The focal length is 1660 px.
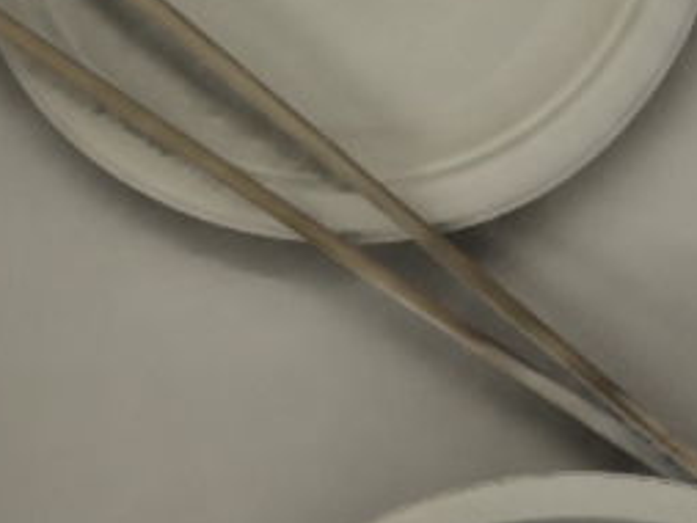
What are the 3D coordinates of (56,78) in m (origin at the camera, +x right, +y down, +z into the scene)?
(-0.057, -0.036, 0.327)

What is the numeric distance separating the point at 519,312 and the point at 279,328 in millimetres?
54

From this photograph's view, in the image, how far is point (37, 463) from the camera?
0.344m

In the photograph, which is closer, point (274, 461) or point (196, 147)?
point (196, 147)

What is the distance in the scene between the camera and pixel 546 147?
0.317 m

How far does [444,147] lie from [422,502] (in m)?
0.082

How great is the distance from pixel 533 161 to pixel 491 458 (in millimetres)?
62

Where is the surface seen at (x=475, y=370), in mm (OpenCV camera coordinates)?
(26, 22, 334)

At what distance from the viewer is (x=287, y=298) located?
0.339 metres

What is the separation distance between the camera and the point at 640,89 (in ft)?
1.039

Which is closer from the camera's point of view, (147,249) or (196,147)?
(196,147)

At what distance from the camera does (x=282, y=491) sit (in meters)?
0.338

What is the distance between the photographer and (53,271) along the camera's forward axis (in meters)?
0.345

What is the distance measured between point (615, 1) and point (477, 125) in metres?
0.036

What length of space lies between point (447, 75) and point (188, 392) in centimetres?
8.3

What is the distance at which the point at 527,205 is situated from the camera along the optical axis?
0.334 meters

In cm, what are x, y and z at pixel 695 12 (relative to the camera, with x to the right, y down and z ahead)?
(6.7, -4.8, 31.9)

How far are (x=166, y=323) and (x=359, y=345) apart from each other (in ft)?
0.132

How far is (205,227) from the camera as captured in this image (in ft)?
1.121

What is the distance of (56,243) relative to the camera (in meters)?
0.345
